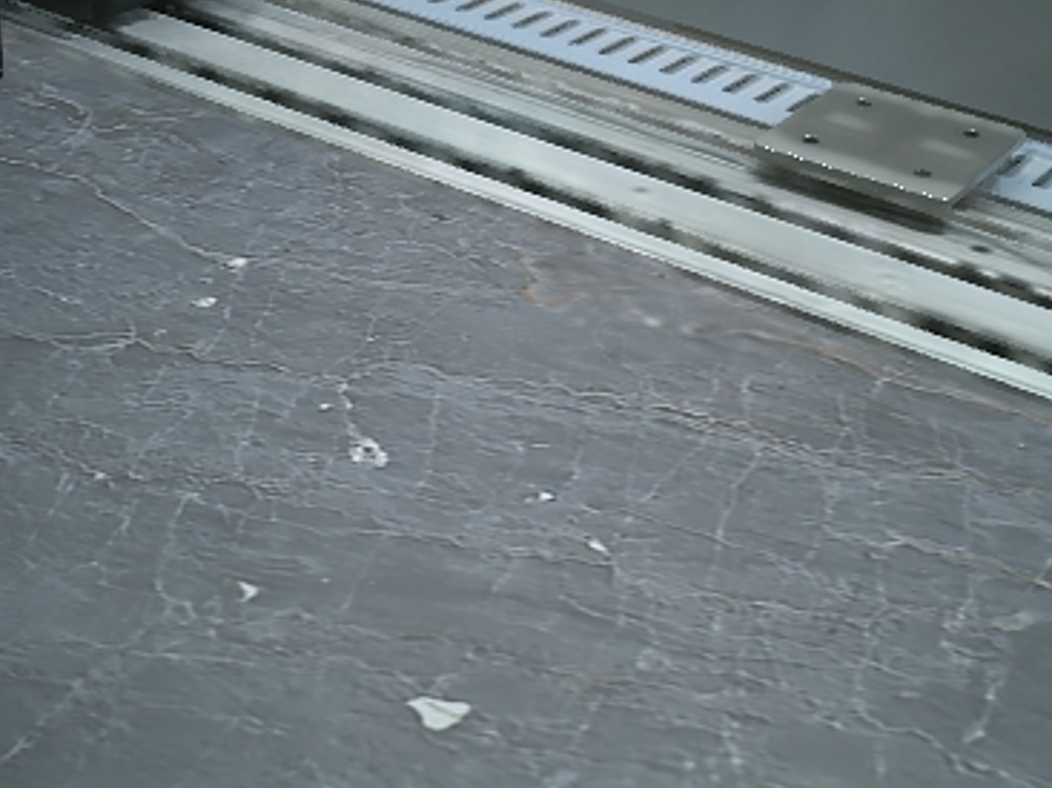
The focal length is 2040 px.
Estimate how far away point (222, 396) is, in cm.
44.6
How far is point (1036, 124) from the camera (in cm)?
58.4
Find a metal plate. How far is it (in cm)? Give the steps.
Location: (915, 150)
Edges: (788, 116), (989, 171)
Apparent size = √((989 − 788)² + (171 − 116)²) = 208 px
Real size ≈ 5.9 cm
Distance from the camera = focal length × real size ÷ apparent size = 2040 × 5.9 ÷ 208 = 57.9 cm
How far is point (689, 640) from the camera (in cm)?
38.0
